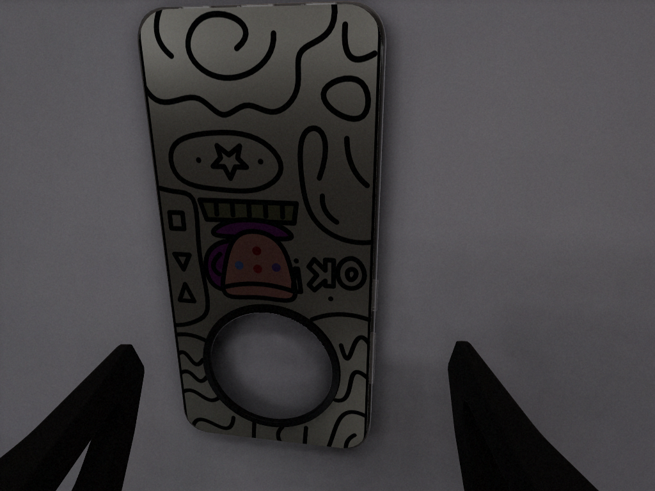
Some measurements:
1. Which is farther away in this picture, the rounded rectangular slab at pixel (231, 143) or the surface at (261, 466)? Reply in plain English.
Between the rounded rectangular slab at pixel (231, 143) and the surface at (261, 466), the more distant from the lens is the surface at (261, 466).
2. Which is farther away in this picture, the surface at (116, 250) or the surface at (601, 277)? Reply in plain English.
Between the surface at (116, 250) and the surface at (601, 277), the more distant from the lens is the surface at (116, 250).
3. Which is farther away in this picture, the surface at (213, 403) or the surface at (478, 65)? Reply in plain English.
Between the surface at (213, 403) and the surface at (478, 65), the more distant from the lens is the surface at (213, 403).
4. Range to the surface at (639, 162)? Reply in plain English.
The depth of the surface at (639, 162) is 0.140 m.
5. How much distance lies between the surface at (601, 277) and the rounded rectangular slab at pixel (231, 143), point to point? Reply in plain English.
The distance from the surface at (601, 277) to the rounded rectangular slab at pixel (231, 143) is 0.136 m.
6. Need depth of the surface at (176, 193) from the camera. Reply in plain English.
The range from the camera to the surface at (176, 193) is 0.157 m.
